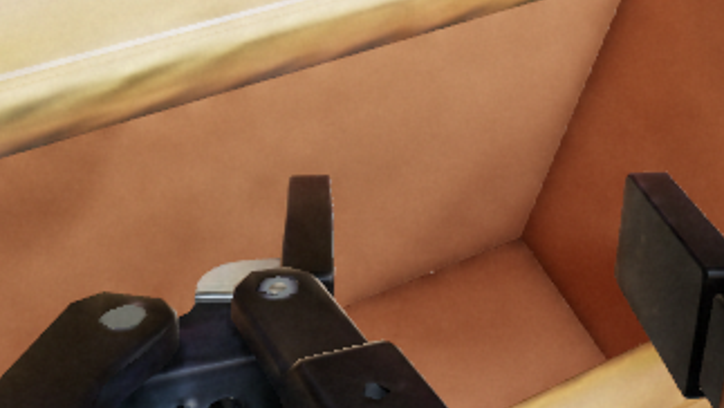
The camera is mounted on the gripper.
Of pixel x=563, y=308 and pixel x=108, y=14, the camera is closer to pixel x=108, y=14.
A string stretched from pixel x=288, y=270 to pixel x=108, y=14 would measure six centimetres.
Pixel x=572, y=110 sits fifty-four centimetres from the camera.
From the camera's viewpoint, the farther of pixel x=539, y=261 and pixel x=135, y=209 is pixel x=539, y=261.
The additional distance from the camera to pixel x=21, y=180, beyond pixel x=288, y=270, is twenty-five centimetres.
